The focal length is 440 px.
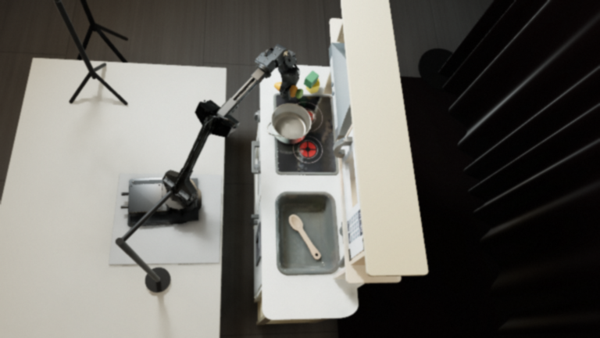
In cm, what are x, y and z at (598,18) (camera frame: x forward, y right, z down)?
(133.2, 89.8, -45.3)

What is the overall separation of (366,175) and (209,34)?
150.4 cm

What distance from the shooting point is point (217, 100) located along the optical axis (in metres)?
1.515

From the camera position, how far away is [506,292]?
5.676 feet

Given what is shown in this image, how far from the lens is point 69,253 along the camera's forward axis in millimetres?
1259

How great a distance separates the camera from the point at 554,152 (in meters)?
1.541

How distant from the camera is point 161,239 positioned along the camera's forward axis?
1.306m

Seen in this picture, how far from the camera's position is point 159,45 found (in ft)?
6.778

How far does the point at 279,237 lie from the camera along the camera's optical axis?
129.1 cm

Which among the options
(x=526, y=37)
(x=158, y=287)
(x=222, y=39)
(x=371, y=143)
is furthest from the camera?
(x=222, y=39)

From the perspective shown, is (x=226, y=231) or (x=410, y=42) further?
(x=410, y=42)

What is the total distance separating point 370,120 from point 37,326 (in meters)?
1.027

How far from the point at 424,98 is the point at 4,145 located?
1864mm

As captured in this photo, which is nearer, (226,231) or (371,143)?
(371,143)

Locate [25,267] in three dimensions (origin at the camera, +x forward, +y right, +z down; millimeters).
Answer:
(1228, -764, 275)

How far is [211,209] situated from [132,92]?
489mm

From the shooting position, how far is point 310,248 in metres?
1.295
